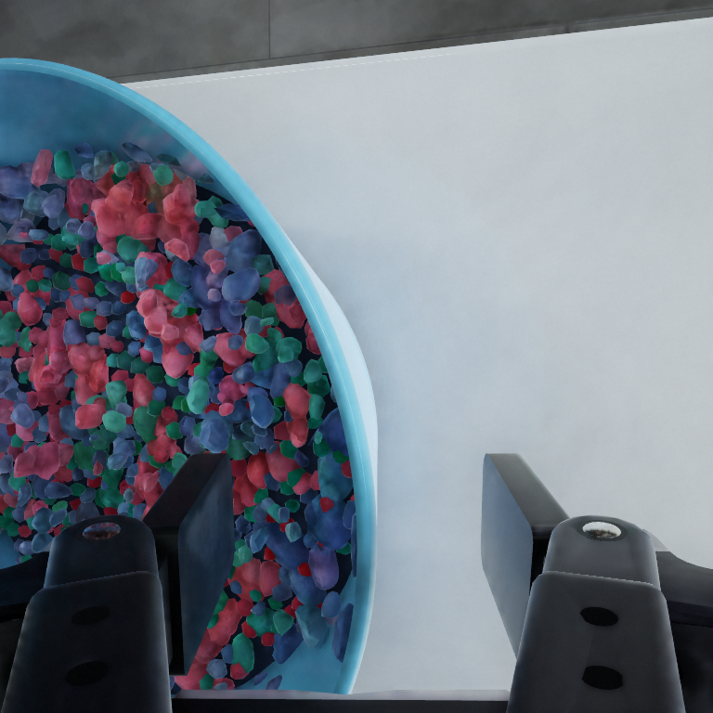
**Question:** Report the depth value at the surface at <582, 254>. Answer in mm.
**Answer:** Roughly 169 mm.

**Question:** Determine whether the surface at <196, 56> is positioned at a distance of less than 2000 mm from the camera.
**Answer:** yes

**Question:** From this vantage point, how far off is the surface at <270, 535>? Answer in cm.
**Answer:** Roughly 18.4 cm.

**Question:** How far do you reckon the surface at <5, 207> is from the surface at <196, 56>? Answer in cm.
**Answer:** My estimate is 114.3 cm.

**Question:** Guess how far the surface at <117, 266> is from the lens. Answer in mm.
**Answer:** About 177 mm from the camera.

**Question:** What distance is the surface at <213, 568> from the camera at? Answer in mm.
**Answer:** It's 120 mm away.

